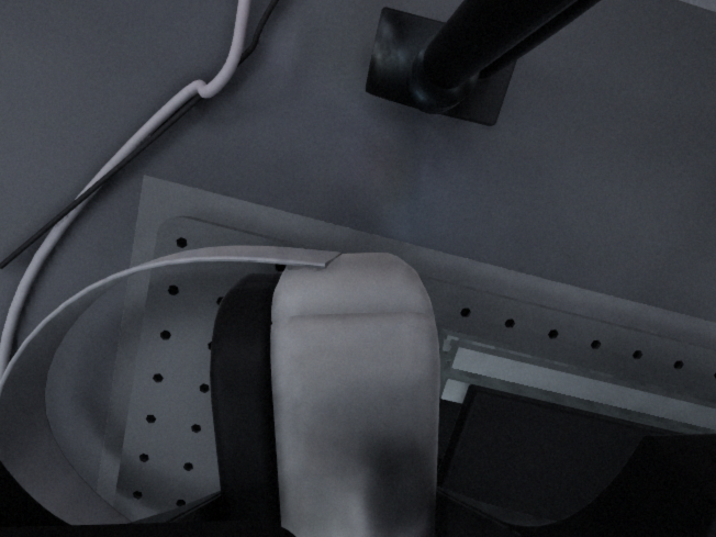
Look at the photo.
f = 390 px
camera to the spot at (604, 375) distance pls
~21.2cm
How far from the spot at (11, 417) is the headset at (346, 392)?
~17.7cm
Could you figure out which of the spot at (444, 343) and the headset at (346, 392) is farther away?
the spot at (444, 343)
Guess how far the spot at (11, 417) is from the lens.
~17.4cm
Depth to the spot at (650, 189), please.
~22.2cm
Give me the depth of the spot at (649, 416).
~20.9cm
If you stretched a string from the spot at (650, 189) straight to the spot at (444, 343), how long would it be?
~14.0cm
